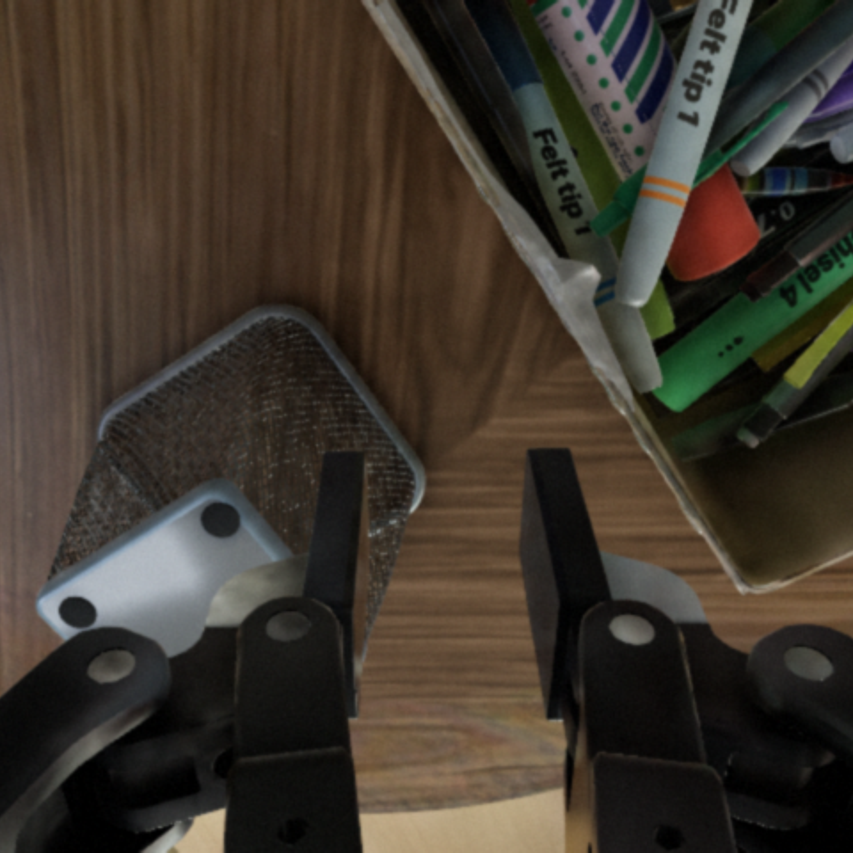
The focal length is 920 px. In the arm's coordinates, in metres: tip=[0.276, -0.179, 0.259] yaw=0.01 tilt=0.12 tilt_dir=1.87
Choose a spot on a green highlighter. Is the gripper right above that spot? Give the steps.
Green highlighter: pixel (727, 327)
Spot straight below the gripper: (442, 245)
Error right in the image ≈ 0.086 m
Error up in the image ≈ -0.013 m
Image right, in the arm's axes = (cos(yaw), sin(yaw)) = (cos(0.01), sin(0.01)) = (1.000, 0.010)
Image up, in the arm's axes = (-sin(yaw), cos(yaw)) = (-0.010, 1.000)
Move = error right × image right + error up × image up = 0.086 × (1.000, 0.010) + (-0.013) × (-0.010, 1.000) = (0.086, -0.012) m
New position = tip + move = (0.276, -0.179) + (0.086, -0.012) = (0.362, -0.191) m
Distance to move = √(0.086² + (-0.012)²) = 0.087 m
Lined up (within 0.02 m)? 0.087 ≥ 0.02, so no
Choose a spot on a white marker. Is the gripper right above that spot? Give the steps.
White marker: pixel (697, 66)
Spot straight below the gripper: (442, 245)
Error right in the image ≈ 0.059 m
Error up in the image ≈ 0.061 m
Image right, in the arm's axes = (cos(yaw), sin(yaw)) = (cos(0.01), sin(0.01)) = (1.000, 0.010)
Image up, in the arm's axes = (-sin(yaw), cos(yaw)) = (-0.010, 1.000)
Move = error right × image right + error up × image up = 0.059 × (1.000, 0.010) + 0.061 × (-0.010, 1.000) = (0.058, 0.062) m
New position = tip + move = (0.276, -0.179) + (0.058, 0.062) = (0.334, -0.117) m
Distance to move = √(0.058² + 0.062²) = 0.085 m
Lined up (within 0.02 m)? 0.085 ≥ 0.02, so no
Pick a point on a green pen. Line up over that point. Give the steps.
Green pen: pixel (765, 91)
Spot straight below the gripper: (442, 245)
Error right in the image ≈ 0.078 m
Error up in the image ≈ 0.056 m
Image right, in the arm's axes = (cos(yaw), sin(yaw)) = (cos(0.01), sin(0.01)) = (1.000, 0.010)
Image up, in the arm's axes = (-sin(yaw), cos(yaw)) = (-0.010, 1.000)
Move = error right × image right + error up × image up = 0.078 × (1.000, 0.010) + 0.056 × (-0.010, 1.000) = (0.077, 0.057) m
New position = tip + move = (0.276, -0.179) + (0.077, 0.057) = (0.353, -0.122) m
Distance to move = √(0.077² + 0.057²) = 0.096 m
Lined up before the move (within 0.02 m)? 0.096 ≥ 0.02, so no
